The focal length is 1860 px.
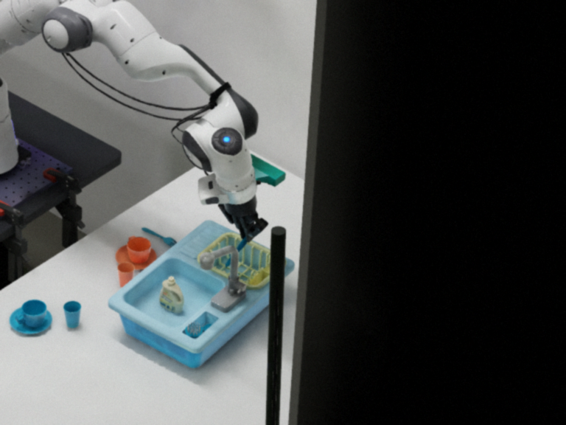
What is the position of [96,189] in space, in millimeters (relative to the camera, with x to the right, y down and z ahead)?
(-551, -66, 5478)

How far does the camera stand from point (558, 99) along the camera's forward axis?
2907 mm

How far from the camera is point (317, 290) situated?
291.7 cm

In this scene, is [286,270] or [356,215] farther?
[286,270]

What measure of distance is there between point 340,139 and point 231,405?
153.8cm

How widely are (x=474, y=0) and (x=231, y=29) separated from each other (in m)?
2.213

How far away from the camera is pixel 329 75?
8.765 ft

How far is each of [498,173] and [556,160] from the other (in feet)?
0.606

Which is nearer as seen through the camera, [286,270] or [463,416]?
[463,416]

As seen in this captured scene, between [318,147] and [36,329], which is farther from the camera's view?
[36,329]

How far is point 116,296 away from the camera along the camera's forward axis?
426.5 cm

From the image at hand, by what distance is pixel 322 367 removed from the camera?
299.4 centimetres

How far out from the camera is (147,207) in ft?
15.371

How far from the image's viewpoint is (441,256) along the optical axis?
283.6cm

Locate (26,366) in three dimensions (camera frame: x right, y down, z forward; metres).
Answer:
(-0.582, 0.348, 4.211)

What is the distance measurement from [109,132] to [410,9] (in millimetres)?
2892

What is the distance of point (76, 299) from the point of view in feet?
14.427
